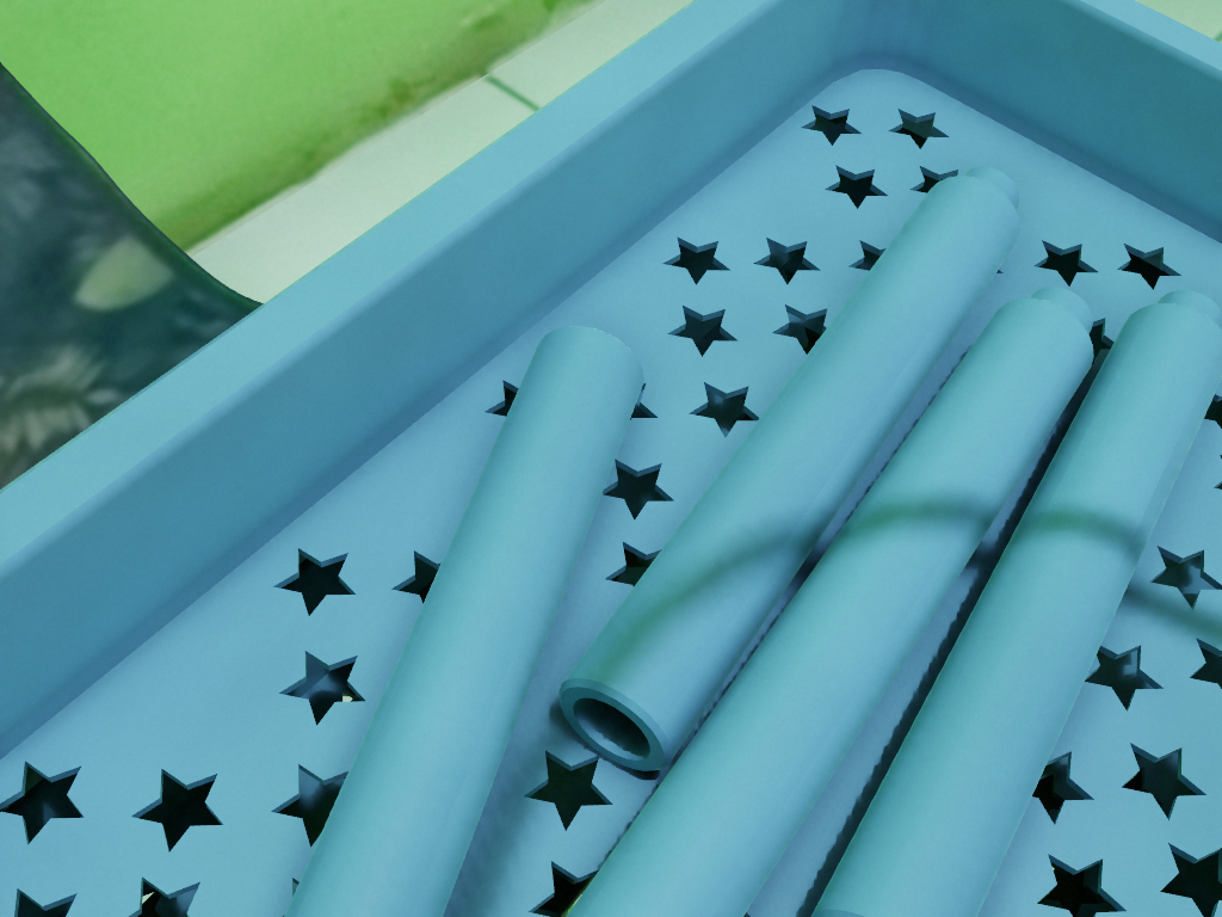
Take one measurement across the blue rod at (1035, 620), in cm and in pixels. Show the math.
Physical size ≈ 1.9 cm
Opposite edges: (982, 592), (1097, 653)
Apparent size = √((1097 − 982)² + (653 − 592)²) = 130 px
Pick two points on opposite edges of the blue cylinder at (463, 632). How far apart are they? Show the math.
Physical size ≈ 1.8 cm
Opposite edges: (418, 612), (536, 665)
Apparent size = √((536 − 418)² + (665 − 612)²) = 129 px
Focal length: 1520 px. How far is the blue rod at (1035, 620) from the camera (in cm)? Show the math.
Depth = focal length × physical size / apparent size = 1520 × 1.9 / 130 = 22.2 cm
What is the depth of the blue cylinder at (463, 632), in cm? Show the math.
Depth = focal length × physical size / apparent size = 1520 × 1.8 / 129 = 21.2 cm
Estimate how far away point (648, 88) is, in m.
0.27
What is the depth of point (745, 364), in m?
0.27
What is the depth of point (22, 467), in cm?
68.4
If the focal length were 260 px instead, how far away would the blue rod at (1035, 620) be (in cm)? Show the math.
Depth = focal length × physical size / apparent size = 260 × 1.9 / 130 = 3.8 cm
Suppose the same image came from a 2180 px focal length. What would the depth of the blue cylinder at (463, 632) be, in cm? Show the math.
Depth = focal length × physical size / apparent size = 2180 × 1.8 / 129 = 30.4 cm
